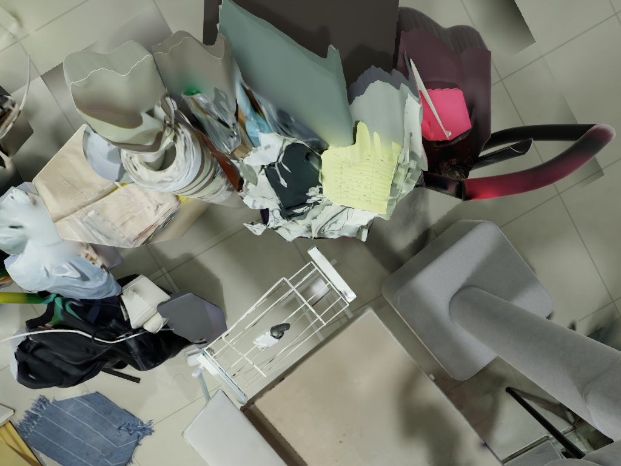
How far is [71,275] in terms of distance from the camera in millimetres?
1152

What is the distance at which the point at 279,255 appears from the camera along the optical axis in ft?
4.980

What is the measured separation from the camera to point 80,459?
1552 mm

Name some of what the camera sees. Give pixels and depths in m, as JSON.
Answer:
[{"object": "yellow paper sheet", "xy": [362, 179], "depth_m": 0.666}, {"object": "white wire rack", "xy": [227, 380], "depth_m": 0.664}, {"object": "black backpack", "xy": [75, 367], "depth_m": 1.219}, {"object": "pale blue bag", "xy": [31, 267], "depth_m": 1.119}]

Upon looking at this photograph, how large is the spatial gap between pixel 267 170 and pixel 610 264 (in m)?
1.785

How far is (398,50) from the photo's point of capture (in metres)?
0.765

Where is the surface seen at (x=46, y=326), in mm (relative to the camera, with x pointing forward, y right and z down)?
(1139, -927, 330)

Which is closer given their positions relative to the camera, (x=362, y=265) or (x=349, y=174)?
(x=349, y=174)

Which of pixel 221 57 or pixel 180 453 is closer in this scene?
pixel 221 57

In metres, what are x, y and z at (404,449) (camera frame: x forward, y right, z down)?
(0.683, 0.199, 0.457)

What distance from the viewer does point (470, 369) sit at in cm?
130.5

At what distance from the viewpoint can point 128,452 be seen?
1.556 m

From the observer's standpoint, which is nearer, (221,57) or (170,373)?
(221,57)

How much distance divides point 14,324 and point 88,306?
64.2cm

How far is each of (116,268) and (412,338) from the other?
143.9 centimetres

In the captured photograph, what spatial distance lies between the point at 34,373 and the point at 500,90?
2231 millimetres

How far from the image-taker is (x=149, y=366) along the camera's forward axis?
125.1cm

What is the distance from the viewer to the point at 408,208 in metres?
1.519
